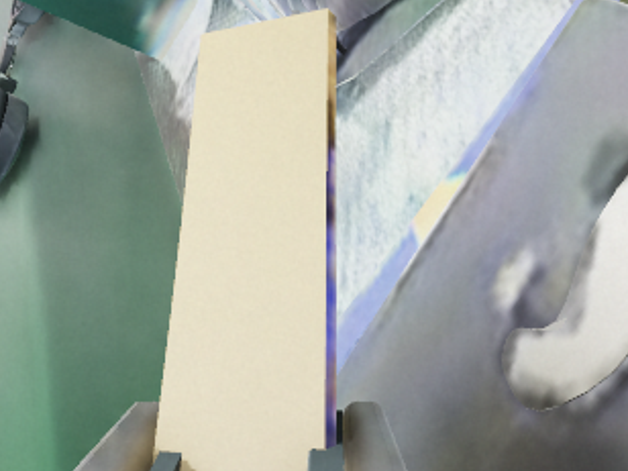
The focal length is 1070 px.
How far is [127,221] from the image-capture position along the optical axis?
642 millimetres

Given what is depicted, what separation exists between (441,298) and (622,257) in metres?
0.043

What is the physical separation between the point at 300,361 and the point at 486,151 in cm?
10.5

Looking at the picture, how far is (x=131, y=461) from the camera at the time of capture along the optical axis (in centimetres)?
8.8

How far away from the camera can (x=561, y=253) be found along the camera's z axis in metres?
0.159

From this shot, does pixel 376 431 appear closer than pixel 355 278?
Yes

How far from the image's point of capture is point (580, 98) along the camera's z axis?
17.2 centimetres

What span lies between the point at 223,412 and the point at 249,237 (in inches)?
0.77

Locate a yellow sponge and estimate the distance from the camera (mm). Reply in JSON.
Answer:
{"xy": [253, 98], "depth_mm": 118}

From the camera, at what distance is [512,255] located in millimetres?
170

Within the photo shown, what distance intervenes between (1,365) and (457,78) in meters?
0.452

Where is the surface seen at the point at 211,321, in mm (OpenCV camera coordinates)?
(-10, 8, 102)

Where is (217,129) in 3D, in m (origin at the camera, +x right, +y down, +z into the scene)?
(-0.011, -0.012, 0.116)

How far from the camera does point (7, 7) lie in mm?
1196

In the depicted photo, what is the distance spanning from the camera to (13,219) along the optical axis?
85.0 cm

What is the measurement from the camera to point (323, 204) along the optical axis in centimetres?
10.7

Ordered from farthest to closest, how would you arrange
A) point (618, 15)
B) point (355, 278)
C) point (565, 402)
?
1. point (355, 278)
2. point (618, 15)
3. point (565, 402)
